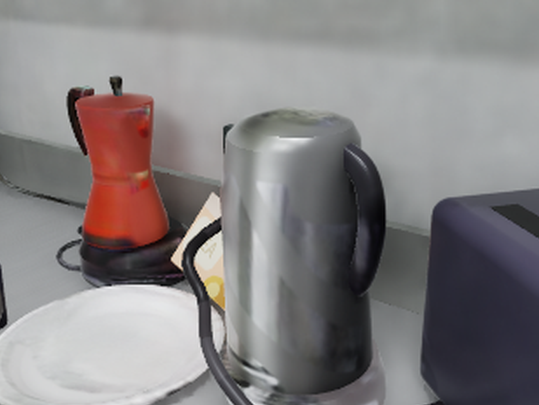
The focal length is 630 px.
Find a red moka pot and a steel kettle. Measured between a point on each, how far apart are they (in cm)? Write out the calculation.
Red moka pot: pixel (115, 196), depth ~ 79.7 cm
Steel kettle: pixel (290, 184), depth ~ 51.2 cm
Difference in the image plane ~ 21.8 cm
Depth difference = 79.7 - 51.2 = 28.5 cm
Straight-line distance = sqrt(difference in the image plane**2 + depth difference**2) = sqrt(21.8**2 + 28.5**2) = 35.9 cm
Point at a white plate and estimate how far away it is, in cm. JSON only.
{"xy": [122, 367], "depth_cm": 63.8}
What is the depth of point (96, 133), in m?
0.77
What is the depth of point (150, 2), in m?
0.88
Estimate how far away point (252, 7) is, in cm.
79.0
